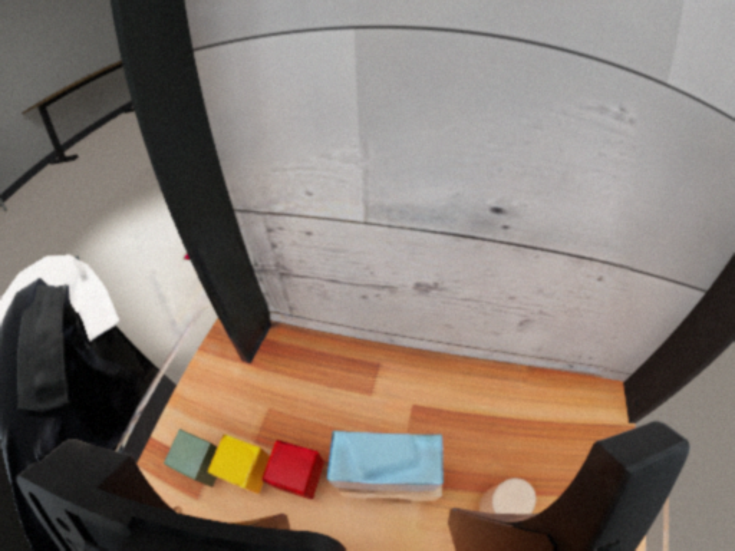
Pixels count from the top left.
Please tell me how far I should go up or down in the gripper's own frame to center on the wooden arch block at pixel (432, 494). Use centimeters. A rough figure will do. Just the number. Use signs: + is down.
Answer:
2
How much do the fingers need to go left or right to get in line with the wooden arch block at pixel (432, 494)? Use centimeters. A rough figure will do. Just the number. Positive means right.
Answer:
4
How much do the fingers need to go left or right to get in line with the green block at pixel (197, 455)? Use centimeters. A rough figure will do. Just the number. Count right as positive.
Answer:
-11
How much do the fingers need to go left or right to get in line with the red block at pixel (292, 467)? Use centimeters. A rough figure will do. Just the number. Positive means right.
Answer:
-5
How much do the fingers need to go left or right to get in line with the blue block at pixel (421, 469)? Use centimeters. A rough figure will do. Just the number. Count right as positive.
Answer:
3
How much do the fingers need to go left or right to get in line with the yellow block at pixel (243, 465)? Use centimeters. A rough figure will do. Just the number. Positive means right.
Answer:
-8
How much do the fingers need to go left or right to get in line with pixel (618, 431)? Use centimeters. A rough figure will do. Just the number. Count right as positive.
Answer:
20
